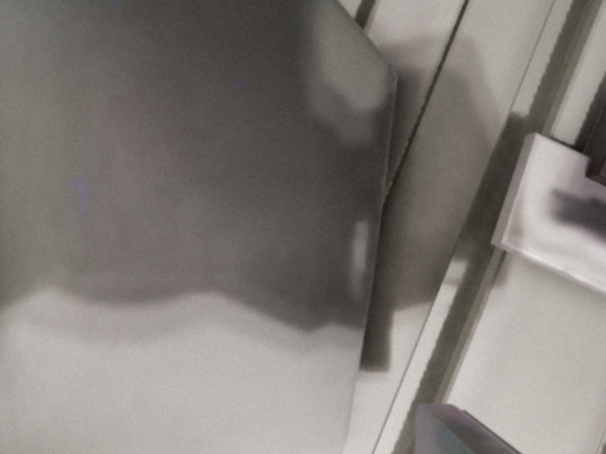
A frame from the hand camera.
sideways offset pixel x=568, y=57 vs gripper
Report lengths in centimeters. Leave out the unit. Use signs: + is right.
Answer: 9.1
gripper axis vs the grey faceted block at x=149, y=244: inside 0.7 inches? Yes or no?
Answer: no
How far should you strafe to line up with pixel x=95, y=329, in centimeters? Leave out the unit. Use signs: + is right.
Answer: -1.3
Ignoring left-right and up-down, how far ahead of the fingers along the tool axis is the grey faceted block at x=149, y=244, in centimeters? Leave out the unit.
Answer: 0.9
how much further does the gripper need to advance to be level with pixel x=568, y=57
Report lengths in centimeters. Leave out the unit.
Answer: 3.9
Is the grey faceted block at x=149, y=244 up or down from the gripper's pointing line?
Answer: up
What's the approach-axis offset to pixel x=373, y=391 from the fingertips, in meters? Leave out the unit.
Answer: 0.027
